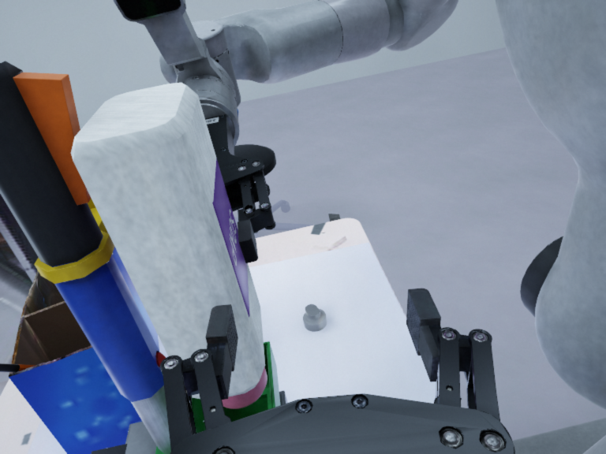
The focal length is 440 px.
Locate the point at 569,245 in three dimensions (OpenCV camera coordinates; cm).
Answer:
(19.7, 1.4, 32.7)

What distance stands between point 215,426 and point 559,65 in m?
0.238

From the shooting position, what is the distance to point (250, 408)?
34.4 centimetres

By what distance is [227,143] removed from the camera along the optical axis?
32.8cm

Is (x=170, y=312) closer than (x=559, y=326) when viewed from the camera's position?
Yes

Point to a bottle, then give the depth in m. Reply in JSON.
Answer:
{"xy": [188, 268], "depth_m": 0.194}

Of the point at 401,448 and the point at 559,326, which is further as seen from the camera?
the point at 559,326

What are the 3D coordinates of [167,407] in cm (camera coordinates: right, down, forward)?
(-4.1, 5.5, 13.5)

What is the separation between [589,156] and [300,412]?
234 mm

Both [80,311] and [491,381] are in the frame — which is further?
[80,311]

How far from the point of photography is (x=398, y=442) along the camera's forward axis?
116 mm

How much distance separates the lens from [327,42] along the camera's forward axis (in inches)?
20.10

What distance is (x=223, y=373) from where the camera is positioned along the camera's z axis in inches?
5.94

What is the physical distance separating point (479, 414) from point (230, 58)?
0.412 metres

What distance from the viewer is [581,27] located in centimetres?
20.6

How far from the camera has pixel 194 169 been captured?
0.180 metres

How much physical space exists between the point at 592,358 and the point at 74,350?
536 mm

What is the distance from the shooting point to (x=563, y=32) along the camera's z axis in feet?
0.715
